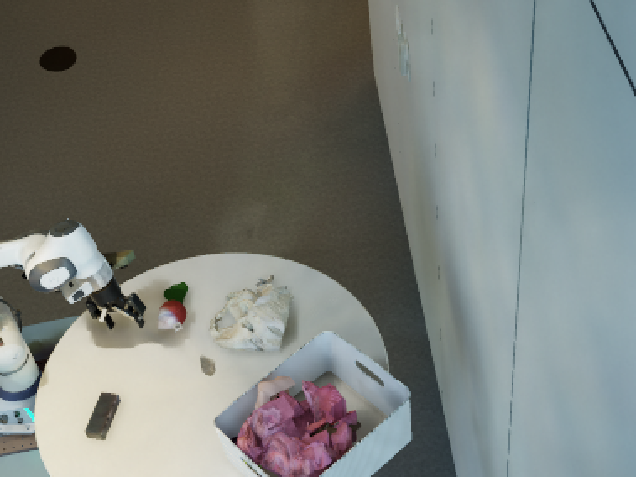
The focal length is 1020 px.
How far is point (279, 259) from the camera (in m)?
2.868
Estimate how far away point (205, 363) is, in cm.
265.5
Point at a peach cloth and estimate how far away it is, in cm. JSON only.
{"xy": [265, 388], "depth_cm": 235.4}
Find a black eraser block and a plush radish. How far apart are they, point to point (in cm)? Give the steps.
Black eraser block: at (101, 427), depth ≈ 253.1 cm
Plush radish: at (170, 319), depth ≈ 269.6 cm
Difference across the image ≈ 30.7 cm
Depth difference = 269.6 − 253.1 = 16.5 cm
Total distance = √(difference across the image² + depth difference²) = √(30.7² + 16.5²) = 34.9 cm
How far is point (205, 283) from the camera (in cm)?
284.8
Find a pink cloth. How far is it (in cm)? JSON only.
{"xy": [262, 440], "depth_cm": 227.8}
